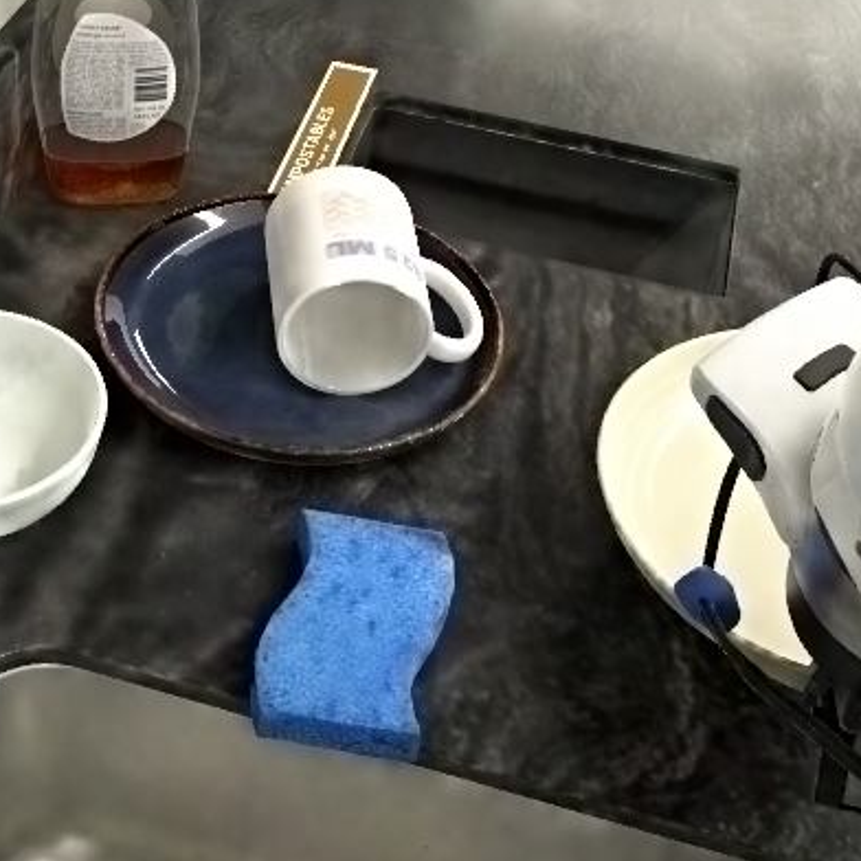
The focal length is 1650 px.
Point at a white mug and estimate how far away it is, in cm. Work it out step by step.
Pixel: (328, 323)
Edges: (321, 169), (396, 382)
Apparent size = √((396 − 321)² + (382 − 169)²) = 226 px
Real size ≈ 12.0 cm
Depth = focal length × real size / apparent size = 1650 × 12.0 / 226 = 87.6 cm
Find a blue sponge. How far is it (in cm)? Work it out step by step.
Pixel: (306, 688)
Edges: (268, 620), (432, 649)
Apparent size = √((432 − 268)² + (649 − 620)²) = 167 px
Real size ≈ 7.5 cm
Depth = focal length × real size / apparent size = 1650 × 7.5 / 167 = 74.1 cm
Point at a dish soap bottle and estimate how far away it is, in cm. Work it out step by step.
Pixel: (124, 53)
Edges: (31, 47), (199, 47)
Apparent size = 199 − 31 = 168 px
Real size ≈ 9.5 cm
Depth = focal length × real size / apparent size = 1650 × 9.5 / 168 = 93.3 cm
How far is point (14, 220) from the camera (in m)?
0.98
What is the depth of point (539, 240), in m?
1.16
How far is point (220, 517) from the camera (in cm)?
79.9
